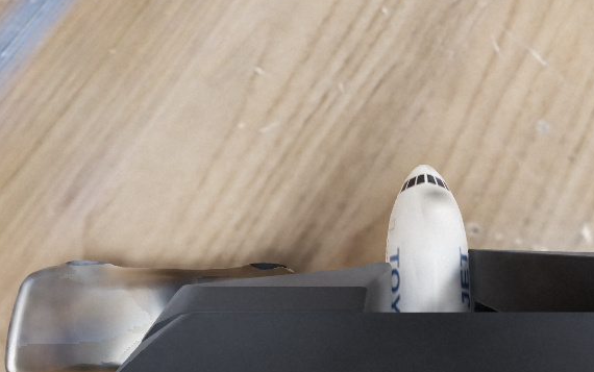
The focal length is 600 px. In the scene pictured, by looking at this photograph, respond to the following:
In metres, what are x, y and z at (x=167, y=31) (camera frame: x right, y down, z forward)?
(-0.048, -0.059, 0.237)

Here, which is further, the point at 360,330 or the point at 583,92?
the point at 583,92

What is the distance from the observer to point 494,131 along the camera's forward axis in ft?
0.67

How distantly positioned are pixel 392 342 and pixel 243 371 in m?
0.01

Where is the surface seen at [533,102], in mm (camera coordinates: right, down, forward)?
(84, -30, 206)

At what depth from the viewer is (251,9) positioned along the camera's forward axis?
0.768ft

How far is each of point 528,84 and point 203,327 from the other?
0.19 metres

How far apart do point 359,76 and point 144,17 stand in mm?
87

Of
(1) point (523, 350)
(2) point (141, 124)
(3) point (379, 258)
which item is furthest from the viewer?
(2) point (141, 124)

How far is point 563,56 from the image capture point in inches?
8.23

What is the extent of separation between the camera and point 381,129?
21.2cm

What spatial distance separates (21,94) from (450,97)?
6.22 inches

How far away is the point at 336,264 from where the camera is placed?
0.662 feet

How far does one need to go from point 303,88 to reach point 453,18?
0.205ft

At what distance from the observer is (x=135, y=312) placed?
0.18m

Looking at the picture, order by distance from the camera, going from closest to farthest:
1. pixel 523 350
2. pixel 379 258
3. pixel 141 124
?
pixel 523 350 < pixel 379 258 < pixel 141 124

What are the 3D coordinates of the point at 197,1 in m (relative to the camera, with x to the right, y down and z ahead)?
(-0.037, -0.071, 0.239)

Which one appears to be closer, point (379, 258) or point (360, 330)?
point (360, 330)

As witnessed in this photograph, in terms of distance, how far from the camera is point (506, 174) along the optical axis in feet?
0.66

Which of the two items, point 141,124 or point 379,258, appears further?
point 141,124

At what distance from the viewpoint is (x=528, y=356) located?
0.151 feet

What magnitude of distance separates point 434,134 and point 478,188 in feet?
0.08

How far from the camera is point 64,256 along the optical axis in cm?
21.8
